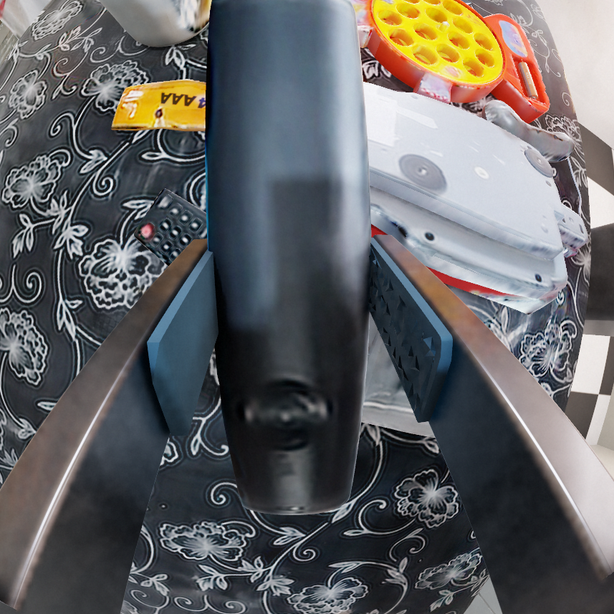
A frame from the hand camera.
Is the separation between the orange battery packet located at (156, 113) and the camera under 30 centimeters? Answer yes or no. Yes
From where this photo was taken, how far away is point (288, 18)? Tell me briefly. 6.0 centimeters, roughly.
What's the z-distance of point (178, 563) from the camera? Tell me briefly. 21.6 centimeters.
Give me the range from the camera to point (275, 51). Answer in a sentence. It's about 6.3 centimeters away.
Who is nearer to the camera, point (358, 355) or point (433, 576)? Tell me briefly. Going with point (358, 355).
Measure how far the orange battery packet located at (156, 113) and point (358, 355) are from each other. Tell me briefly. Estimated: 23.8 centimeters.
I need to know which of point (484, 544) and point (547, 251) is farther from the camera. Answer in a sentence. Point (547, 251) is more distant.
